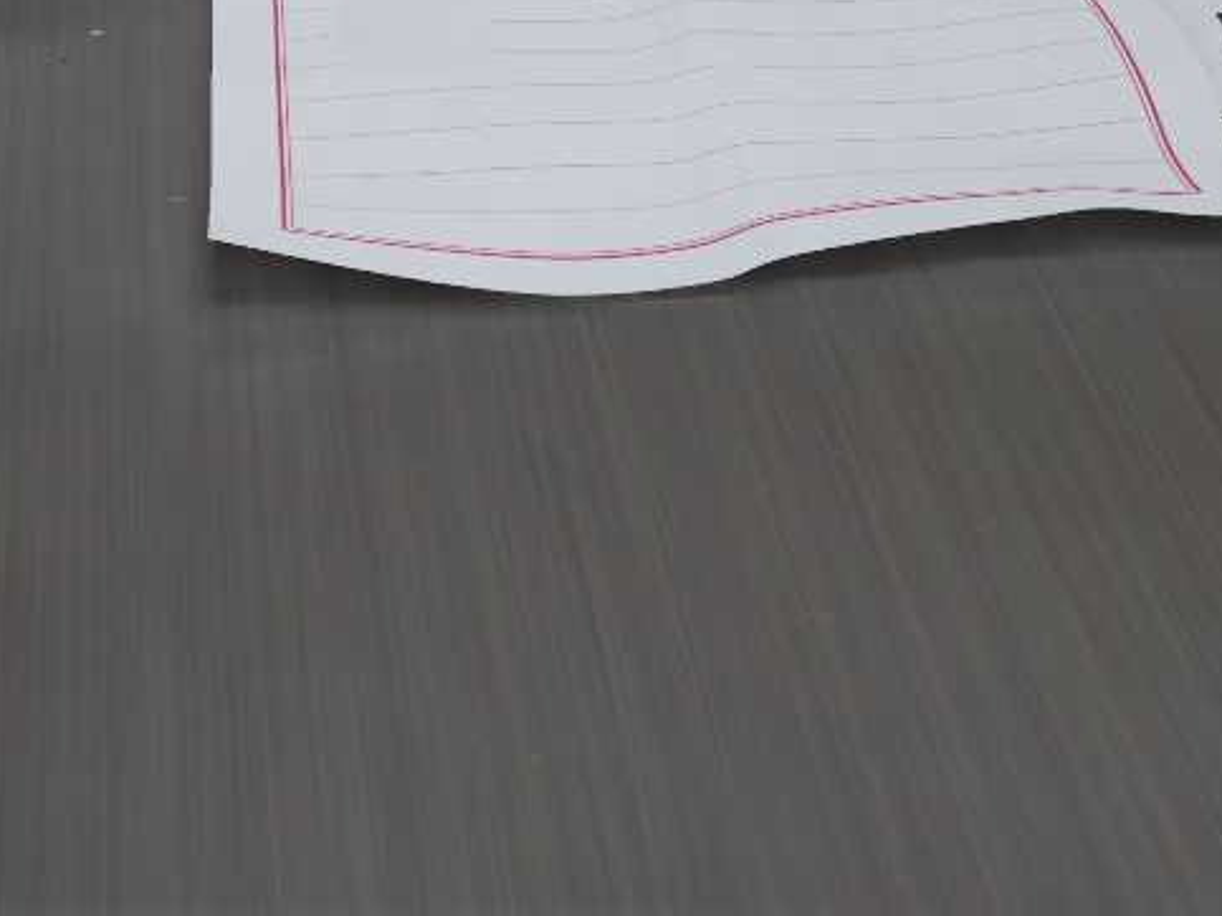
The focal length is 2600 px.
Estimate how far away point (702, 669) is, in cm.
50.6
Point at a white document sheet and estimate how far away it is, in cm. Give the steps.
Pixel: (838, 79)
Endpoints: (212, 132), (1163, 13)
Span in the image = √((1163 - 212)² + (132 - 13)²) = 958 px
Real span ≈ 25.0 cm
Distance from the camera = focal length · real span / span in the image = 2600 · 25.0 / 958 = 67.8 cm
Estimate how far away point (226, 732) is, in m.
0.50
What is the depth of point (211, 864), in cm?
47.0
